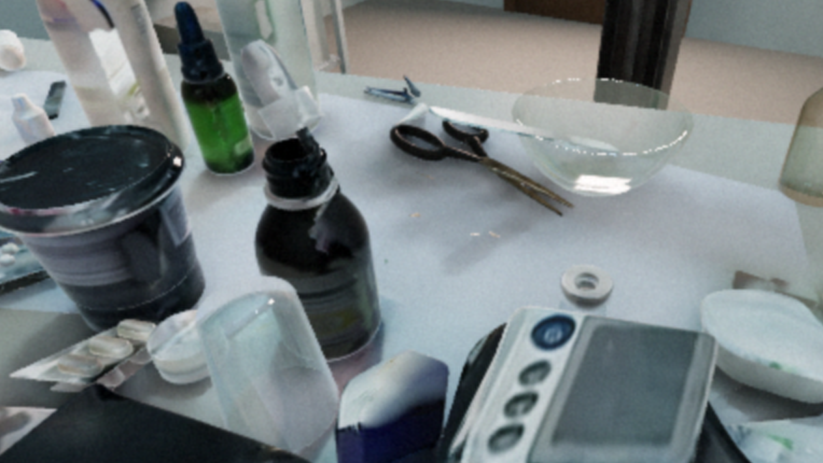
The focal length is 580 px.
Quick check: width of the green dropper bottle located at (x=213, y=133)?
roughly 4 centimetres
Which has the larger depth value, the green dropper bottle located at (x=213, y=133) or the clear plastic cup located at (x=256, y=357)?
The green dropper bottle sits farther back.
Okay, and how long is the green dropper bottle located at (x=213, y=133)?
7 centimetres or so.
What's the 3D distance the clear plastic cup located at (x=256, y=357) to the green dropper bottle located at (x=213, y=133)?
approx 24 centimetres
